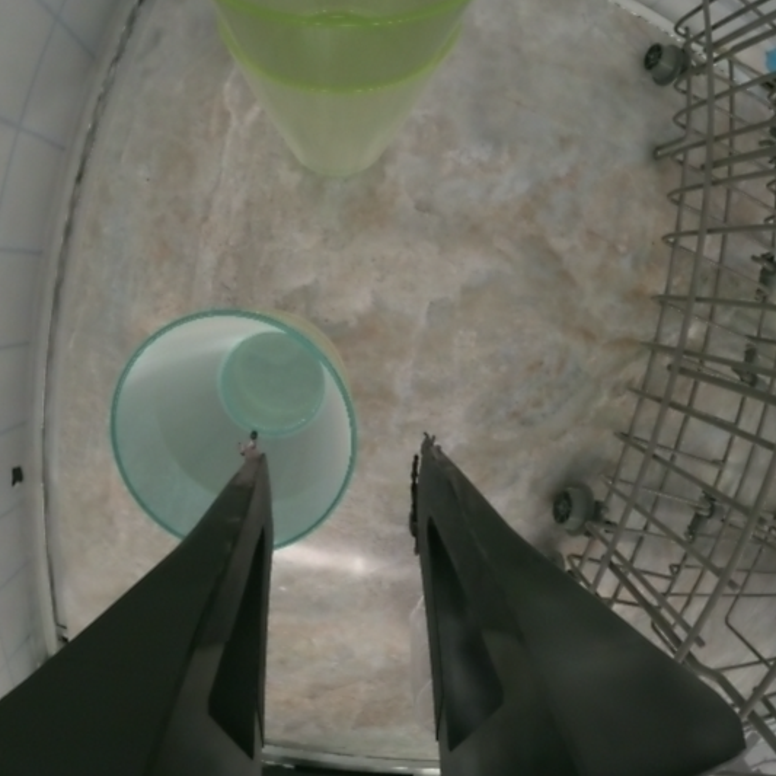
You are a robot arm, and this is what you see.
In this wrist-cam shot, is the grey wire dish rack at (578, 519) on the left or the right side of the fingers?
Right
How far do the fingertips need to slide left or right to match up with the tall clear green cup at (355, 124)?
Right 0.3 inches
what's the side-to-side gap from the fingers to point (475, 438)
Right 3.5 inches
